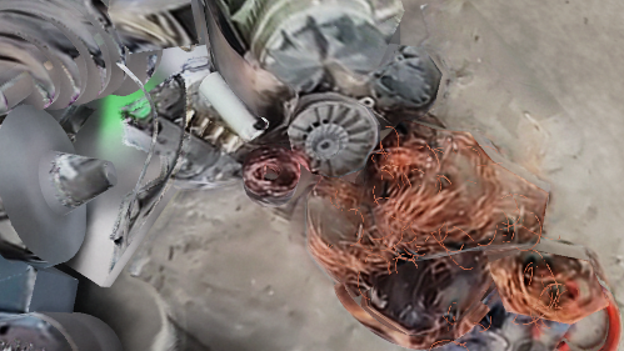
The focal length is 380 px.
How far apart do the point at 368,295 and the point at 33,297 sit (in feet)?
0.827

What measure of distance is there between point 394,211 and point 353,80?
0.129 meters

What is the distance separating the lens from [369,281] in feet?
1.093

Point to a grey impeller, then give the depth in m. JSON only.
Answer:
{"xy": [315, 133], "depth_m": 0.364}

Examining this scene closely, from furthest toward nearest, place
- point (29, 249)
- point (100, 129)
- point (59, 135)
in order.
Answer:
1. point (100, 129)
2. point (59, 135)
3. point (29, 249)

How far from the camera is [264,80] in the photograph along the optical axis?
0.328 meters

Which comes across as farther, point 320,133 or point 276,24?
point 320,133

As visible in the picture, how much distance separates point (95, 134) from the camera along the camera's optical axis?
0.368m

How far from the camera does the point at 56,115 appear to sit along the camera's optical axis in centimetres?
36.7

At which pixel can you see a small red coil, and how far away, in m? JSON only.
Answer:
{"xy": [268, 190], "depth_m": 0.346}

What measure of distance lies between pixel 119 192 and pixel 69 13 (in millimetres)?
152

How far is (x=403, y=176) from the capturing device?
1.053ft

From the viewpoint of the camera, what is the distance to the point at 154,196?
353 millimetres

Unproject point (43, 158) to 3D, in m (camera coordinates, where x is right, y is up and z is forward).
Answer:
(-0.194, 0.013, 0.277)

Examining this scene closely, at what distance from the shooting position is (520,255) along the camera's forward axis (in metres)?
0.342

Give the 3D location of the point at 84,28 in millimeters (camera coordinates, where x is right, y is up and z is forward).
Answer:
(-171, 111, 290)

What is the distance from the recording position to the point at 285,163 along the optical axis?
0.358 metres

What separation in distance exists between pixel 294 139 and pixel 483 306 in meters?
0.217

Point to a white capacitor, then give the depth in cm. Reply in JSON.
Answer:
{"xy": [243, 120], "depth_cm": 37.9}

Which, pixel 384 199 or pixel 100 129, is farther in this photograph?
pixel 100 129
